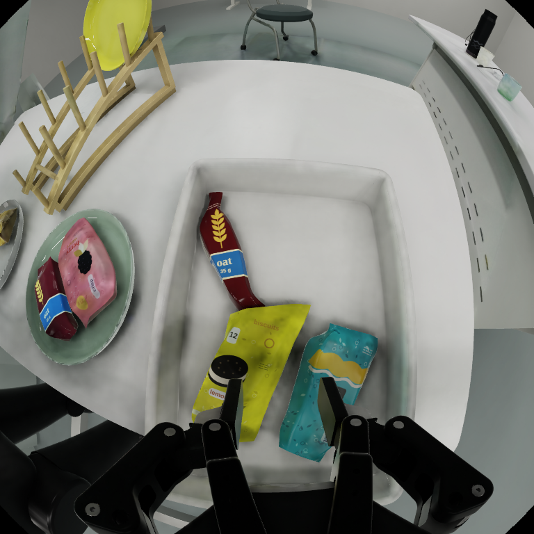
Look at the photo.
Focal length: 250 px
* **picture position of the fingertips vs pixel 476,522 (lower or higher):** Higher.
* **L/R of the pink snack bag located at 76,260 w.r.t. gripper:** Left.
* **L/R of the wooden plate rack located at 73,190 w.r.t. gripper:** Left.
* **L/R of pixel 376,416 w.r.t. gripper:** Right.
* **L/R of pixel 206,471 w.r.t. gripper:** Left.
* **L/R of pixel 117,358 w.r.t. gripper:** Left.
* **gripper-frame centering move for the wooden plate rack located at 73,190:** 28 cm left and 16 cm up.
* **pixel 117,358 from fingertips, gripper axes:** 16 cm left, 3 cm down and 7 cm forward.
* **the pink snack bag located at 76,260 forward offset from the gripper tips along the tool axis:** 9 cm.
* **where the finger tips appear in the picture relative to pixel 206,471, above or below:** Above.
